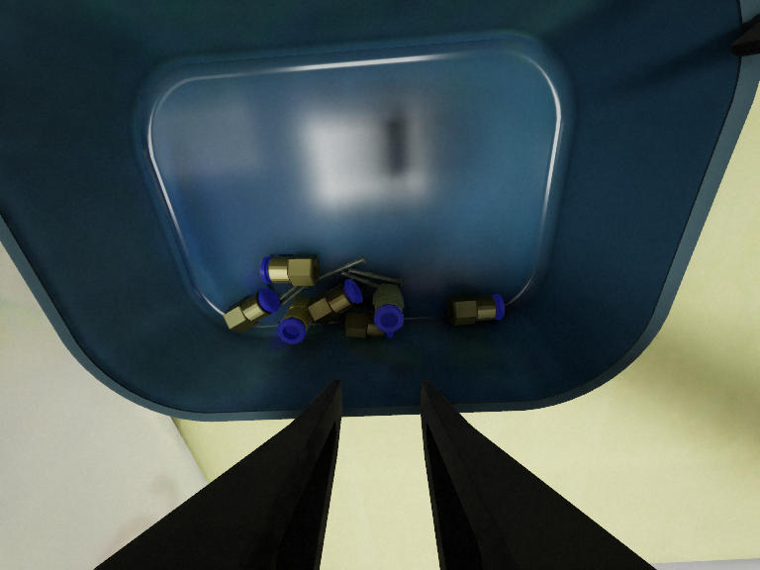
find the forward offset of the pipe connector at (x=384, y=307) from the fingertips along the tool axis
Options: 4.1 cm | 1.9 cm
4.1 cm

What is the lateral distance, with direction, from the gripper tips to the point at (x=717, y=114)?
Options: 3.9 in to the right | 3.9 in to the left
3.9 in to the right

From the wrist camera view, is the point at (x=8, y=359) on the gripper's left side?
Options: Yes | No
Yes

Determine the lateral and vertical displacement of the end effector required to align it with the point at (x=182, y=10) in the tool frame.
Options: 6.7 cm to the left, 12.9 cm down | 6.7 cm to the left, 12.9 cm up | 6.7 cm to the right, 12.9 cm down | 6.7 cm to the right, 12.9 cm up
6.7 cm to the left, 12.9 cm up

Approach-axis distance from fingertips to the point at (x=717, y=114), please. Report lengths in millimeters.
13 mm.

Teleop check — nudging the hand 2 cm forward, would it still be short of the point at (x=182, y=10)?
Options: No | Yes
Yes

